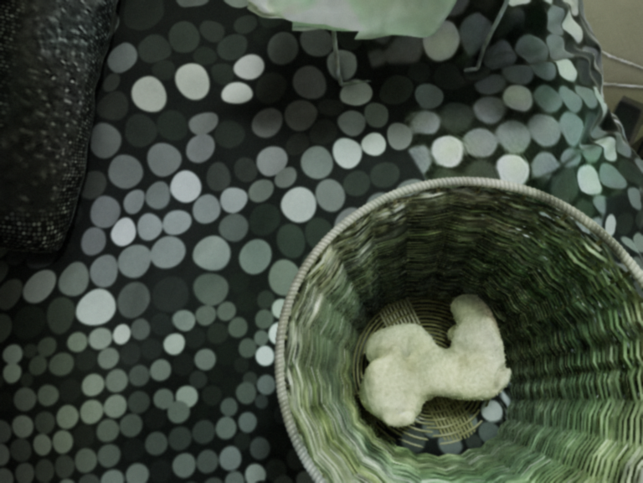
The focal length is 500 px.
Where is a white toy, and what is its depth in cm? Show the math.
Position in the image: (469, 376)
Endpoints: (360, 383), (501, 338)
Span in the image = √((501 - 360)² + (383 - 338)²) = 148 px
Real span ≈ 15.5 cm
Depth = focal length × real span / span in the image = 500 × 15.5 / 148 = 52.4 cm
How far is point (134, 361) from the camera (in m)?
0.612
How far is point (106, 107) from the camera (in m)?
0.698
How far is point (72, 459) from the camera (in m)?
0.588
